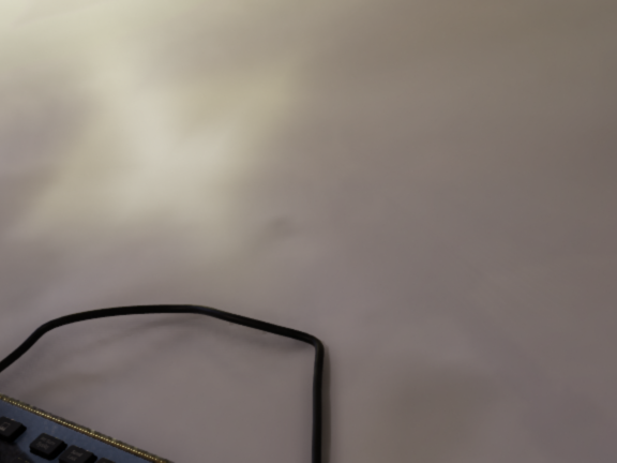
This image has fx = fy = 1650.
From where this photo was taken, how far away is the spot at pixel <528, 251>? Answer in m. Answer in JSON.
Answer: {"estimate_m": 0.748}
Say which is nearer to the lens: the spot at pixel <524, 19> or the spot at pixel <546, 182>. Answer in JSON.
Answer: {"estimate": "spot at pixel <546, 182>"}
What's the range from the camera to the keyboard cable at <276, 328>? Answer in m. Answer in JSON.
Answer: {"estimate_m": 0.730}
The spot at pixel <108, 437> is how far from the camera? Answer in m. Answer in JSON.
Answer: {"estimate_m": 0.664}
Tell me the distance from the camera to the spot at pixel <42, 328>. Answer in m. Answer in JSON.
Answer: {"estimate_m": 0.756}
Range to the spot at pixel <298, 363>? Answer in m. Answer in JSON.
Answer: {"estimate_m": 0.717}
